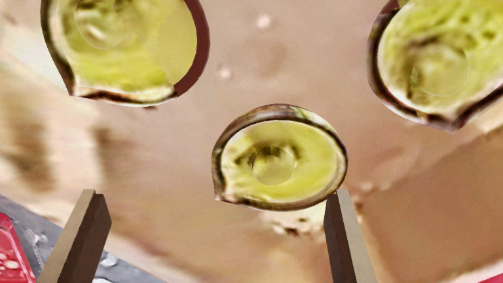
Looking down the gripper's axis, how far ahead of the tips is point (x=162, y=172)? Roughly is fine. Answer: 9 centimetres
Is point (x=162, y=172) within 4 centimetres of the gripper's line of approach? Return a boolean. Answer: false
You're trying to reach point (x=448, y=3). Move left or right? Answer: right
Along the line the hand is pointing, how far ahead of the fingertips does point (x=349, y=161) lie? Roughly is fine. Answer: 9 centimetres
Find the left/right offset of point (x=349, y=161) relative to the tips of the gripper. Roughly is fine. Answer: right: 7 centimetres
